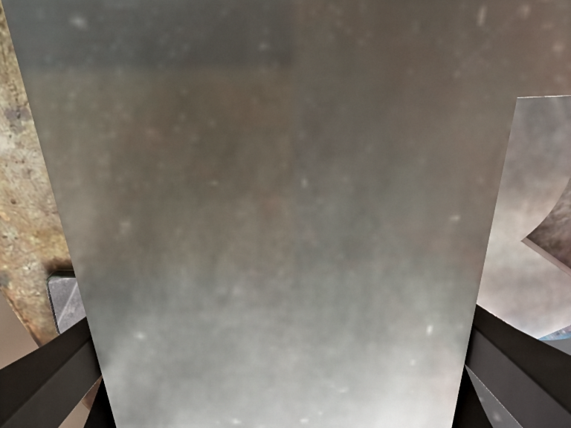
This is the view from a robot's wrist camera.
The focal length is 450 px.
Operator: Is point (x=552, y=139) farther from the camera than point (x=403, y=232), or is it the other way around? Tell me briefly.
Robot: Probably point (x=552, y=139).
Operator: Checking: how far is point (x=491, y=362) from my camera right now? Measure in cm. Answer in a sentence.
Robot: I'd estimate 7.9 centimetres.
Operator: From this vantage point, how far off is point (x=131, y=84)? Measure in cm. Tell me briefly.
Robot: About 6.3 centimetres.
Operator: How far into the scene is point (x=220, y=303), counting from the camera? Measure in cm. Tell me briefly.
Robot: Approximately 7.9 centimetres.
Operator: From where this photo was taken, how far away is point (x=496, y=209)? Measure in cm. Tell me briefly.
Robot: 36.6 centimetres.
